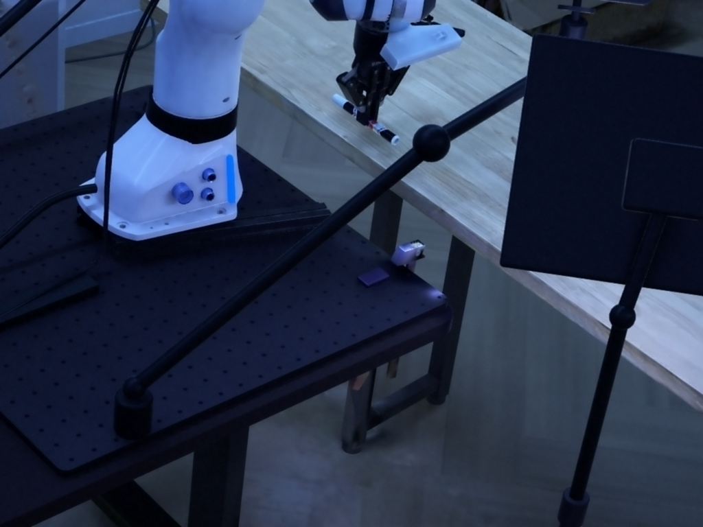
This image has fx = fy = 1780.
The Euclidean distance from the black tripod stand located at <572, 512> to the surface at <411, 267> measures 1.4 ft.
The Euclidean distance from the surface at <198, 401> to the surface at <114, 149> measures 1.3 ft.
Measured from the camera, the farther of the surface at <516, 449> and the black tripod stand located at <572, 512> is the surface at <516, 449>.
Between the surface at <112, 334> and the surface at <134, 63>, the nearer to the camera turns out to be the surface at <112, 334>.
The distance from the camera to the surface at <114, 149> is 7.6 ft.
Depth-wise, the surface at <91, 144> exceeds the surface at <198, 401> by 1.4 ft.
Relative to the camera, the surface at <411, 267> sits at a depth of 7.8 ft.
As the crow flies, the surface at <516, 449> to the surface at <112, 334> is 4.2 ft.
